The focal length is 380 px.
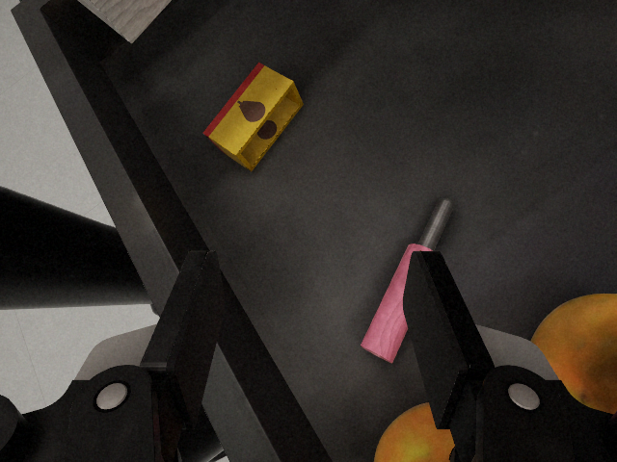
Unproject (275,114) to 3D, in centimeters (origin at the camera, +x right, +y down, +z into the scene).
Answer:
(-2.9, -10.1, 32.3)

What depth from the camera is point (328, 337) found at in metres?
0.270

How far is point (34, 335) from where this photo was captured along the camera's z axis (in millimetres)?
1287

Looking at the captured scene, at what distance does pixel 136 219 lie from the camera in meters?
0.250

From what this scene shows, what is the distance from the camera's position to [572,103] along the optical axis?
270 mm

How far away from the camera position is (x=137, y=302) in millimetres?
544

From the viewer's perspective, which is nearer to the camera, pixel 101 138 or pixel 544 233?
pixel 544 233

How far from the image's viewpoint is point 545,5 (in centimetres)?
29.4

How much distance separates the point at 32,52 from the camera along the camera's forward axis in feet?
1.046

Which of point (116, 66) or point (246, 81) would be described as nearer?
point (246, 81)

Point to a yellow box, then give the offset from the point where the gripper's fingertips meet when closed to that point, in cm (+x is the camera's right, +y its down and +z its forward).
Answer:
[248, 117], offset (-4.9, -10.0, 18.7)

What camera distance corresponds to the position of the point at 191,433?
15.44 inches

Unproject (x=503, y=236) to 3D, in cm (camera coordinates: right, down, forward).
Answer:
(13.4, 0.4, 25.9)

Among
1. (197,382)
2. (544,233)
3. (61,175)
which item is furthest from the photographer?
(61,175)

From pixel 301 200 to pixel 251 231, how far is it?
0.157 ft

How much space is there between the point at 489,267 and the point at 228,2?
1.136 feet

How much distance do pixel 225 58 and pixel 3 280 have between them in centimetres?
28.7

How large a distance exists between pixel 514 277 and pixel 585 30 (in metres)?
0.197
